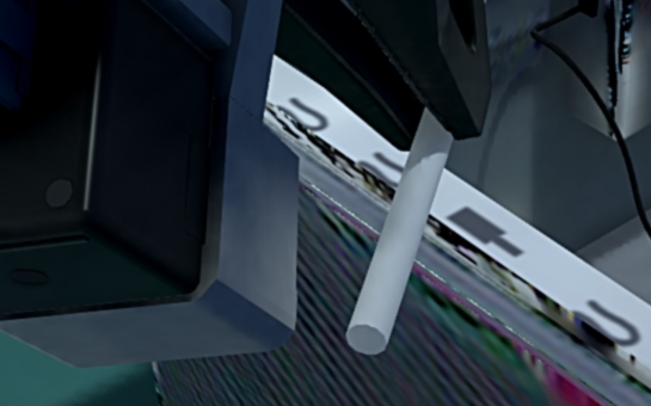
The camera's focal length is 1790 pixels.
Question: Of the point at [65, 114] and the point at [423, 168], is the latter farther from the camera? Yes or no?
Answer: yes

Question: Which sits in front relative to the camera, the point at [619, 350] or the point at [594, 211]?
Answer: Pretty sure it's the point at [619, 350].

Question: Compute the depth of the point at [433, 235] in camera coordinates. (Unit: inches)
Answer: Roughly 14.6 in from the viewpoint.

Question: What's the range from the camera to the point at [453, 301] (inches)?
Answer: Maybe 14.0 in.

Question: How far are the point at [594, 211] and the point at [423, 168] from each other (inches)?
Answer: Roughly 12.4 in in a straight line.

